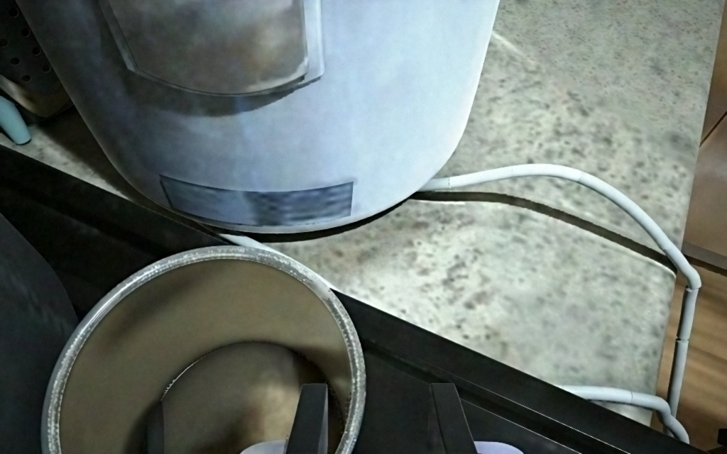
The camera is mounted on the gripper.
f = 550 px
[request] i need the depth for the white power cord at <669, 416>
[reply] 12.1in
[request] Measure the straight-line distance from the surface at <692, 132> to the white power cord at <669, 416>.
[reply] 8.7in
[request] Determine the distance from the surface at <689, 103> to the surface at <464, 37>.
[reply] 10.4in
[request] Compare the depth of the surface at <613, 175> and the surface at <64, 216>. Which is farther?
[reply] The surface at <613, 175>
